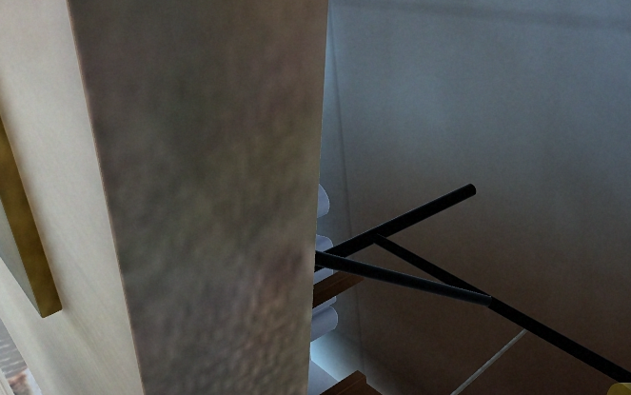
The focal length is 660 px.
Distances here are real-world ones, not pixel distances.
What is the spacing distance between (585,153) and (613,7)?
0.20 m

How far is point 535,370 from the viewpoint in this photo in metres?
1.12

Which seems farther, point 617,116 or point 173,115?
point 617,116

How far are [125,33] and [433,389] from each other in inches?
56.17

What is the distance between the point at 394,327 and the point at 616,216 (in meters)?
0.62

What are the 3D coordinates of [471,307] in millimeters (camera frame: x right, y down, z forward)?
(282, 199, 1193)

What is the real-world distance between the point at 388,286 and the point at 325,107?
0.40 meters

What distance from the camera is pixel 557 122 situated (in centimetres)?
91.8

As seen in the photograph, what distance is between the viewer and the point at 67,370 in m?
0.08

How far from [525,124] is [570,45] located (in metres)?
0.14

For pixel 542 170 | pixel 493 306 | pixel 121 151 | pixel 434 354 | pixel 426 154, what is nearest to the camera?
pixel 121 151

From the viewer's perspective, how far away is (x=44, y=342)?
0.09 m

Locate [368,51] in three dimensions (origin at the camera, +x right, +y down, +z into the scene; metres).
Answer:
(0.095, -0.260, 1.179)

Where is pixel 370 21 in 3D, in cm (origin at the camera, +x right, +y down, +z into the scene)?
(9.6, -30.6, 114.8)

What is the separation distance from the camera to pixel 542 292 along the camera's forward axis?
104.6cm

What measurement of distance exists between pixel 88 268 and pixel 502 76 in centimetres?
97.5

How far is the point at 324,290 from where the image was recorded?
137.8 centimetres

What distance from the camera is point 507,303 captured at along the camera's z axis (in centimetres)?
111.5

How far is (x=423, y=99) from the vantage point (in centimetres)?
110.9

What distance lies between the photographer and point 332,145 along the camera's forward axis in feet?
4.48

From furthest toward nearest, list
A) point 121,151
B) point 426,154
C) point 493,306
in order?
point 426,154, point 493,306, point 121,151

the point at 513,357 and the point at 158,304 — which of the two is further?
the point at 513,357

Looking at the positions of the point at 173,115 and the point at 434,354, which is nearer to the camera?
the point at 173,115
